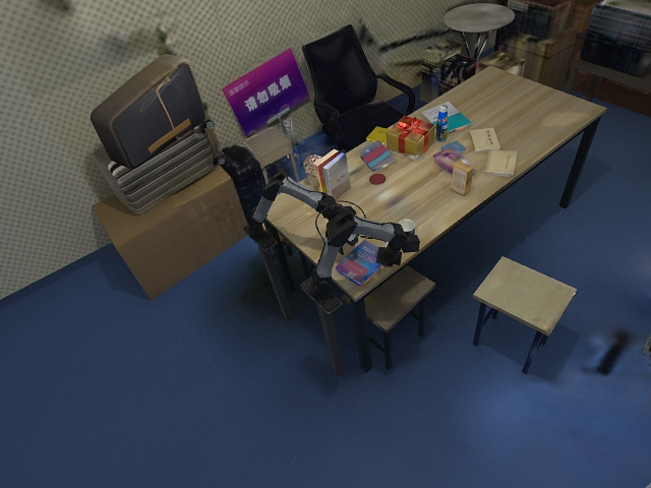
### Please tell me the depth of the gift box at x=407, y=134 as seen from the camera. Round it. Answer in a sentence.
The depth is 2.5 m.

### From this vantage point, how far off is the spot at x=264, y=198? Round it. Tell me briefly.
About 2.0 m from the camera.

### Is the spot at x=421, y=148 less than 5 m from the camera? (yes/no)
yes

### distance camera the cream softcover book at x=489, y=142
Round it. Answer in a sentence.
Its depth is about 2.5 m.

